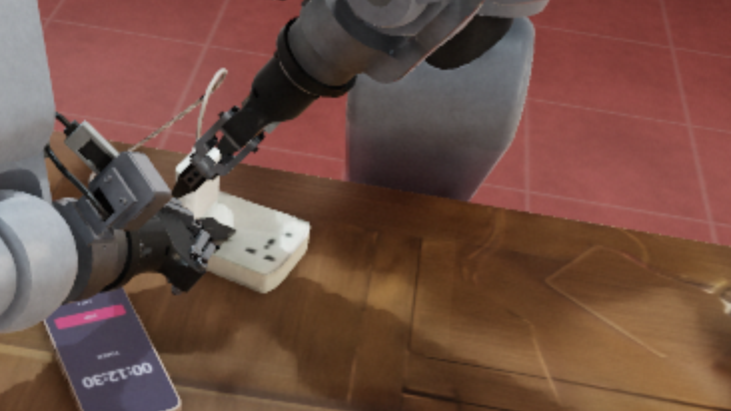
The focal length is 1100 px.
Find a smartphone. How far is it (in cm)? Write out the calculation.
Position in the image: (96, 364)
Edges: (65, 382), (153, 346)
Size in pixels = √((153 - 65)² + (382 - 346)²) = 95 px
Real size ≈ 7.7 cm
Distance = focal length · real size / size in pixels = 1100 · 7.7 / 95 = 89.2 cm
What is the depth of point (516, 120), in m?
1.06
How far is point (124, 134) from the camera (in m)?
2.39
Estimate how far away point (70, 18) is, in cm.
274.6
